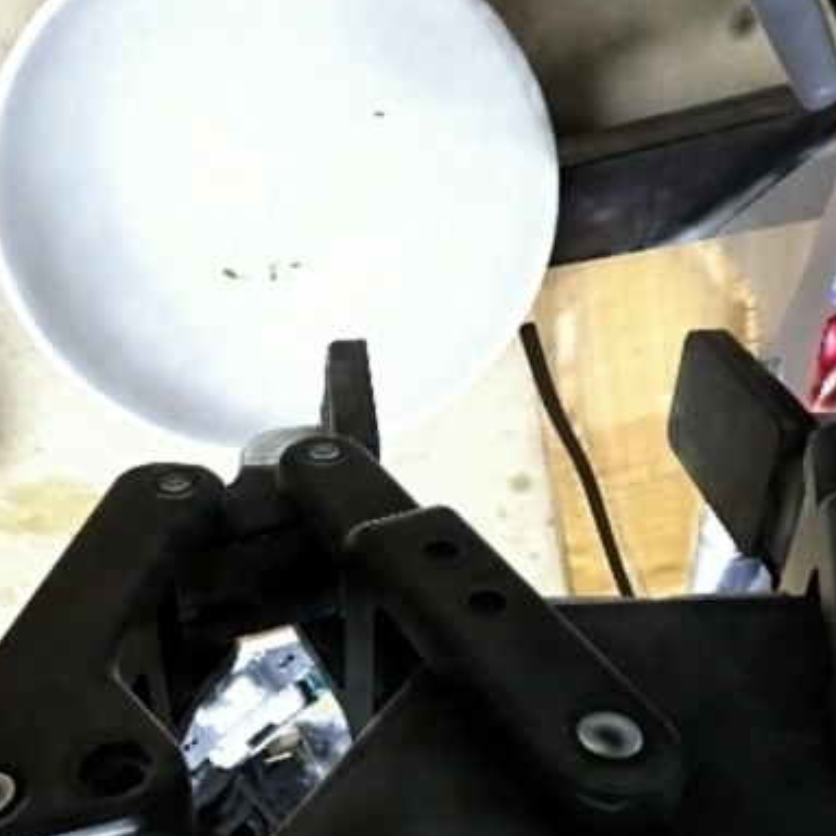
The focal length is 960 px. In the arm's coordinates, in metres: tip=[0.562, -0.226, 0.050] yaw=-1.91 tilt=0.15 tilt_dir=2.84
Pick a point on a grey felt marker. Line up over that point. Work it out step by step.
Grey felt marker: pixel (813, 53)
Going straight down, the gripper lands at: (437, 126)
Error right in the picture ≈ 0.053 m
Error up in the picture ≈ 0.043 m
Picture right, in the arm's axes = (cos(yaw), sin(yaw)) = (cos(-1.91), sin(-1.91)) = (-0.333, -0.943)
Picture up, in the arm's axes = (-sin(yaw), cos(yaw)) = (0.943, -0.333)
Move = error right × picture right + error up × picture up = 0.053 × (-0.333, -0.943) + 0.043 × (0.943, -0.333) = (0.023, -0.064) m
New position = tip + move = (0.562, -0.226) + (0.023, -0.064) = (0.585, -0.290) m
Length of the move = √(0.023² + (-0.064)²) = 0.068 m
Lined up before the move (within 0.02 m)? 0.068 ≥ 0.02, so no
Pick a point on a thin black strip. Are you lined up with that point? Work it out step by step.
Thin black strip: pixel (599, 509)
Going straight down, the gripper lands at: (437, 126)
Error right in the picture ≈ 0.065 m
Error up in the picture ≈ -0.135 m
Picture right, in the arm's axes = (cos(yaw), sin(yaw)) = (cos(-1.91), sin(-1.91)) = (-0.333, -0.943)
Picture up, in the arm's axes = (-sin(yaw), cos(yaw)) = (0.943, -0.333)
Move = error right × picture right + error up × picture up = 0.065 × (-0.333, -0.943) + (-0.135) × (0.943, -0.333) = (-0.149, -0.016) m
New position = tip + move = (0.562, -0.226) + (-0.149, -0.016) = (0.413, -0.242) m
Length of the move = √((-0.149)² + (-0.016)²) = 0.150 m
Lined up (within 0.02 m)? 0.150 ≥ 0.02, so no
